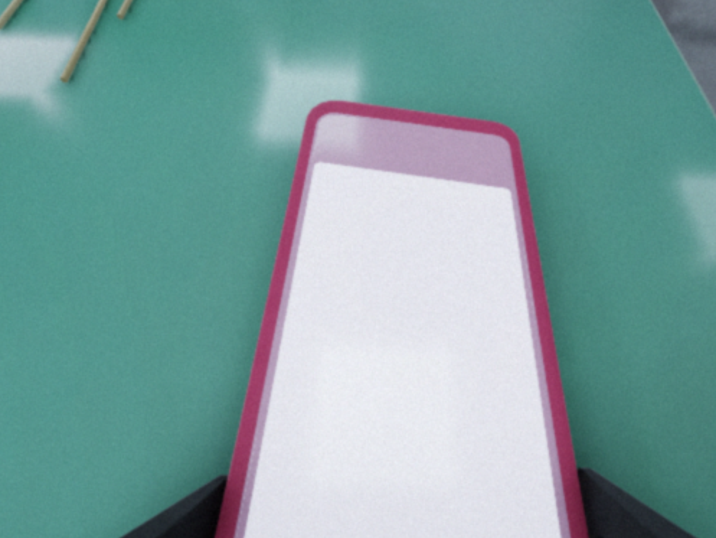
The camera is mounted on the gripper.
Estimate the gripper-frame move that brings the fingertips to the thin tan rod @ [91, 23]. [cm] Digits only. Positive means right and down and forward.
=> (-15.7, -13.6, 16.2)
